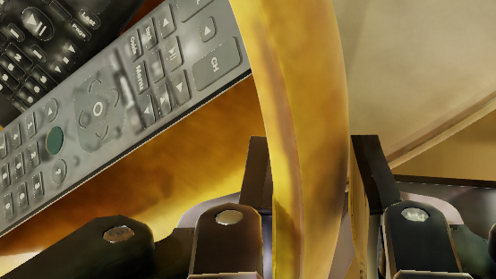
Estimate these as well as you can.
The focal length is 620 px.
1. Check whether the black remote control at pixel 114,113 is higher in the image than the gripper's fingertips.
yes
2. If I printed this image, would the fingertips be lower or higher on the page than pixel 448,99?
lower
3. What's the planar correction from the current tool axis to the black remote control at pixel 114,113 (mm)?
74 millimeters left; 15 millimeters down
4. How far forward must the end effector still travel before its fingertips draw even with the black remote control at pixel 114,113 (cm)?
8.0 centimeters
